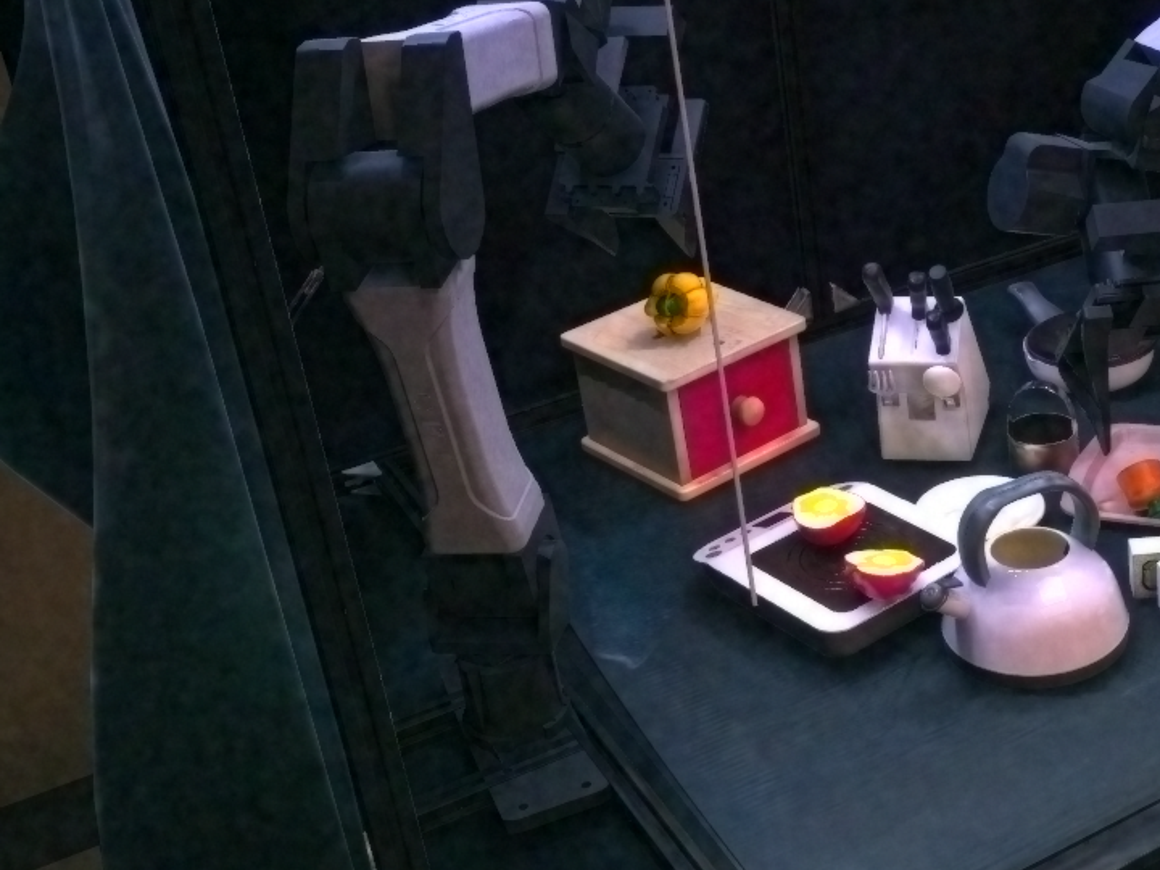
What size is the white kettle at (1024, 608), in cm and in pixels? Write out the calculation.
True size: about 13.5 cm
Edges: (989, 488), (1048, 687)
Apparent size = sqrt((1048 - 989)^2 + (687 - 488)^2) = 208 px
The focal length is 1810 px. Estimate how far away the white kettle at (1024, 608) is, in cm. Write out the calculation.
Distance from the camera = focal length * true size / apparent size = 1810 * 13.5 / 208 = 117.5 cm
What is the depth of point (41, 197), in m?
1.076
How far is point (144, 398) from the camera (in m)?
0.576
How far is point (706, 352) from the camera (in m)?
1.453
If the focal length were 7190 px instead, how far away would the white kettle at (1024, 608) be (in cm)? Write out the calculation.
Distance from the camera = focal length * true size / apparent size = 7190 * 13.5 / 208 = 466.7 cm
